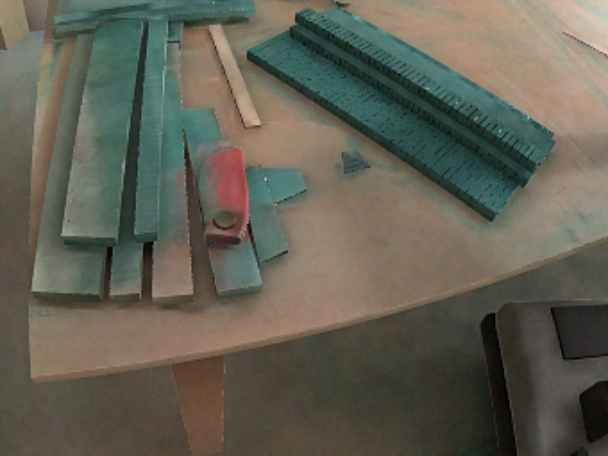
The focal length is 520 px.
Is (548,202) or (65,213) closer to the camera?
(65,213)

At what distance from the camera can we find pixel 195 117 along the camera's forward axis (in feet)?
1.97

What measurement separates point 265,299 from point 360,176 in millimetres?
196

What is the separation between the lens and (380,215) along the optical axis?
56.8cm

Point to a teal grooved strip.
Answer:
[383, 59]

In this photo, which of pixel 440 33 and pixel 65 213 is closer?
pixel 65 213

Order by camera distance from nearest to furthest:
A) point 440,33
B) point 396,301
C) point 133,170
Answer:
point 396,301, point 133,170, point 440,33

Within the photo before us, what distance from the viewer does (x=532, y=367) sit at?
114.7 cm

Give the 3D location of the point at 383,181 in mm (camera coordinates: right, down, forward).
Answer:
(92, -53, 599)

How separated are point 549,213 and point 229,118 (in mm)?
417

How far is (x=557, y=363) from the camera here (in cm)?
115.7

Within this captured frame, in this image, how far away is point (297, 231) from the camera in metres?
0.54

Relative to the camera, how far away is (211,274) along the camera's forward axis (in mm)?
497

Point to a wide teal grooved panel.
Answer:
[335,92]

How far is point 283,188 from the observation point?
567mm

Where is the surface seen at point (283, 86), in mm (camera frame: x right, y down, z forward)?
(-26, -189, 681)

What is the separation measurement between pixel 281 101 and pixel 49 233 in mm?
340

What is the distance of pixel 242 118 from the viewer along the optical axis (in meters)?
0.63

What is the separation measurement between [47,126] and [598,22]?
3.599ft
